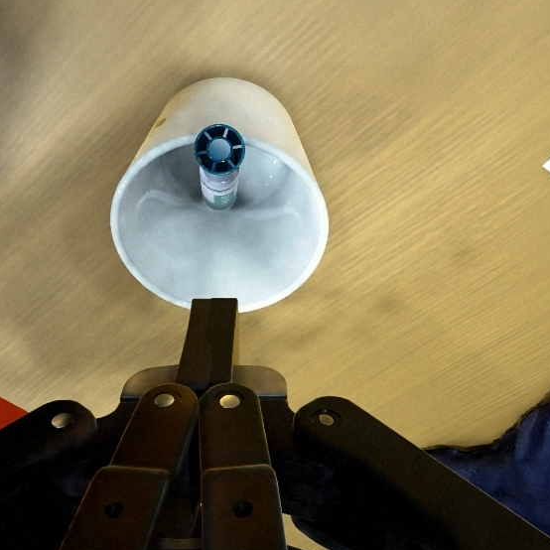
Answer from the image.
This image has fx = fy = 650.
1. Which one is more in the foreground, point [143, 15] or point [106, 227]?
Point [143, 15]
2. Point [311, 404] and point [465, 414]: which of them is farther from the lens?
Point [465, 414]
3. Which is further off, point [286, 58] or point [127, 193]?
Point [286, 58]
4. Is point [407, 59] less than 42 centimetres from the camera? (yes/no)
Yes
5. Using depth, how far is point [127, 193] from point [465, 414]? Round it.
~34 centimetres
